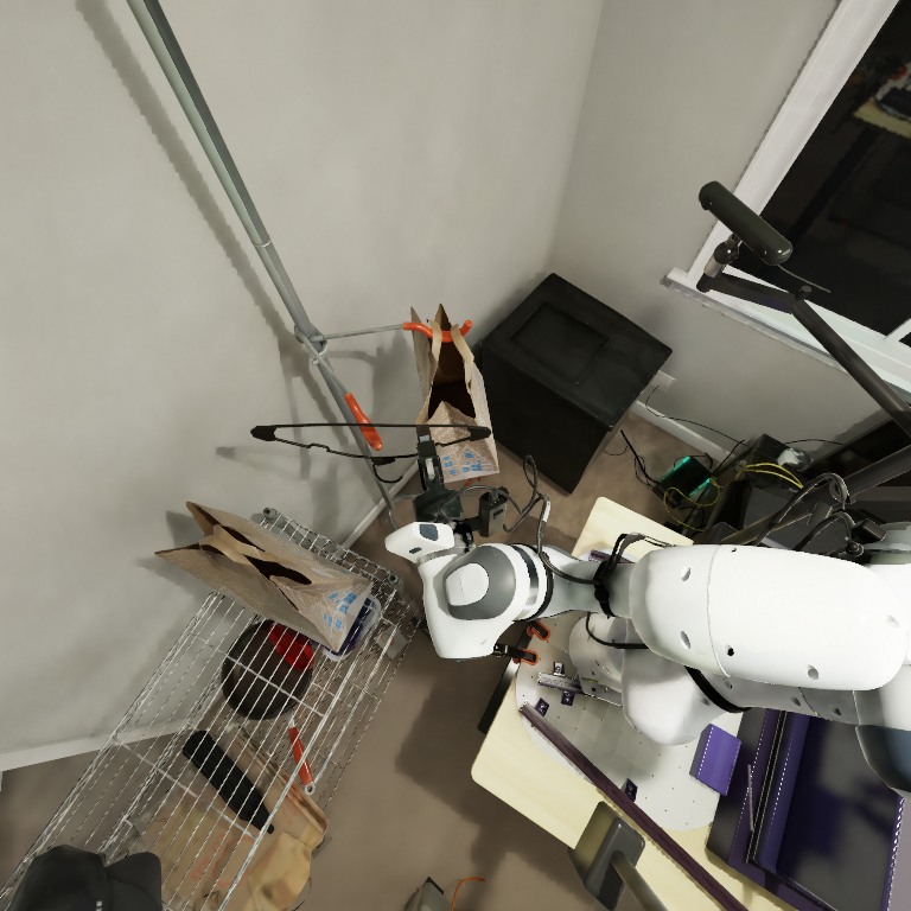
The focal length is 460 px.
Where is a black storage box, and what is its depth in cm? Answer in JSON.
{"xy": [568, 392], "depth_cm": 167.5}
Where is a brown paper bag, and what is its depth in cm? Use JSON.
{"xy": [294, 586], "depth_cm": 85.3}
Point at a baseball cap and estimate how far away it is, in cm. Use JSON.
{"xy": [147, 868], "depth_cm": 87.4}
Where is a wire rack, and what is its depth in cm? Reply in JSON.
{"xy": [408, 601], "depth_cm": 138.3}
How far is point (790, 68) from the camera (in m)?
1.111
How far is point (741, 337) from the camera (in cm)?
172.9
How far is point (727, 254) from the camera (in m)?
0.711
